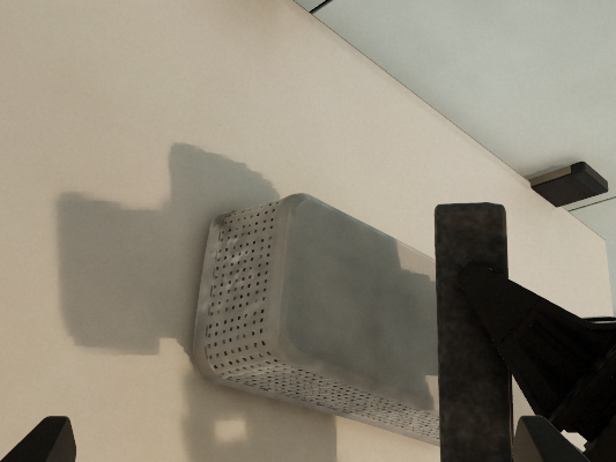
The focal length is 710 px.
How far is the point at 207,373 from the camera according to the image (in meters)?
0.359

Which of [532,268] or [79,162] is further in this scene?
[532,268]

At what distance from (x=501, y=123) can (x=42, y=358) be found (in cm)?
44.8

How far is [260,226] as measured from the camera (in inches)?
14.27

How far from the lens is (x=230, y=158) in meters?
0.418

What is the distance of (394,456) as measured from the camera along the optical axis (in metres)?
0.450

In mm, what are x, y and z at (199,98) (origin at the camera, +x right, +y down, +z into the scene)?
(-64, -78, 414)

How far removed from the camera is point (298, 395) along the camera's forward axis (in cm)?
38.7

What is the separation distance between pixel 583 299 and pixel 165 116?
49.0 cm

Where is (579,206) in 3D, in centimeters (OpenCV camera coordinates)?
(28.0, -2.6, 73.5)

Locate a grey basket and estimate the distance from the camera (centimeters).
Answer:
(381, 320), 37.9 centimeters

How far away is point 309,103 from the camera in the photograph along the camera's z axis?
19.08 inches

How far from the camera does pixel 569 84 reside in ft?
1.857

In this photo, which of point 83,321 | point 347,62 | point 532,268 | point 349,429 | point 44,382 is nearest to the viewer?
point 44,382

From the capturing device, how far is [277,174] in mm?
444

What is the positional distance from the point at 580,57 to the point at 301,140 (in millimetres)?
232

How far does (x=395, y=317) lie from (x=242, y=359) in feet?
0.306

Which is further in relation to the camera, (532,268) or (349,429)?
(532,268)
